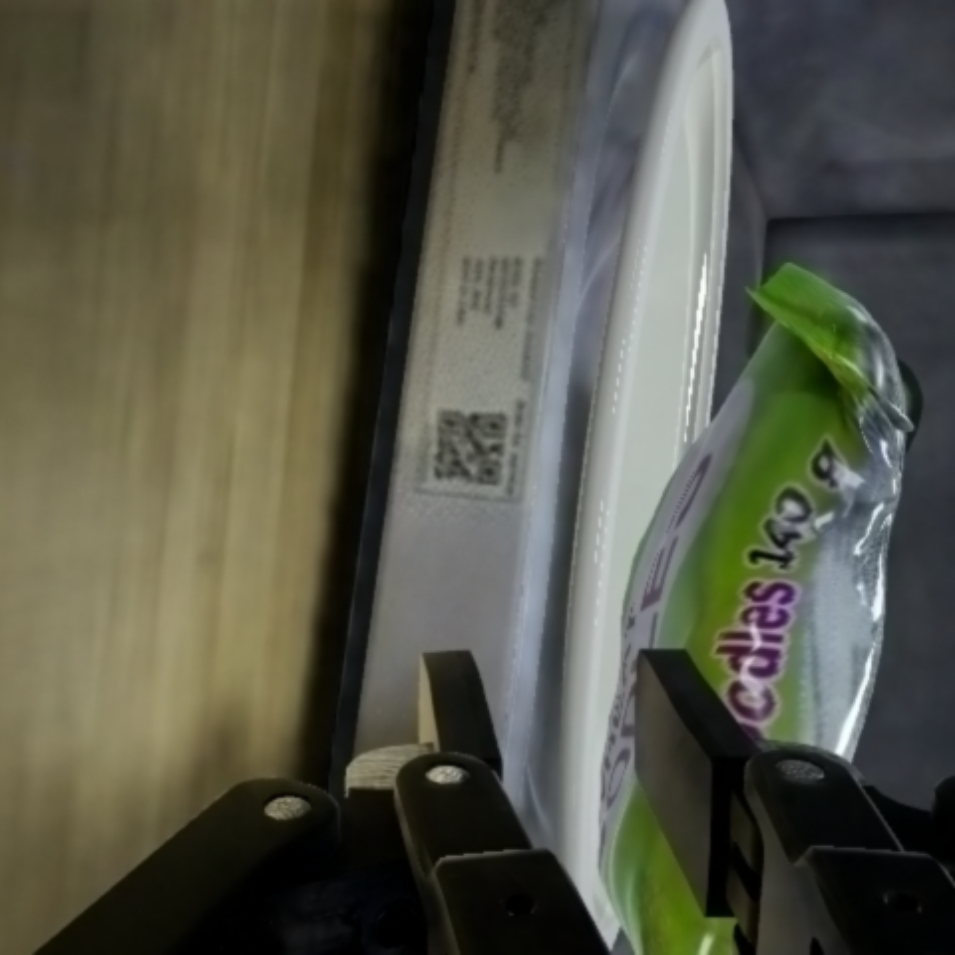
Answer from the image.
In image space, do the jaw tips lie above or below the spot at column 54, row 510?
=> The jaw tips appear below the spot at column 54, row 510 in the picture.
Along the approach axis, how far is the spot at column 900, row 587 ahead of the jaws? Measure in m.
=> 0.246 m.
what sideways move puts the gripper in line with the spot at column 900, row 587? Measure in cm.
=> 18.3 cm to the right to line up with the spot at column 900, row 587.
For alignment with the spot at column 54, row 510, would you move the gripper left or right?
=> Looks like left.
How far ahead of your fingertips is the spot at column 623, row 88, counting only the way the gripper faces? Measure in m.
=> Approximately 0.128 m.
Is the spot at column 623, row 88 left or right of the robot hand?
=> Right, as far as I can tell.
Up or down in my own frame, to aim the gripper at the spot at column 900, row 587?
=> In gripper coordinates, pointing straight at the spot at column 900, row 587 requires the gripper to move down.
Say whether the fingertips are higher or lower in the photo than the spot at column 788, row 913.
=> The fingertips are higher in the photo.
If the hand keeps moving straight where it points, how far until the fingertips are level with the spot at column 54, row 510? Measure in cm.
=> The spot at column 54, row 510 is 0.8 cm ahead.
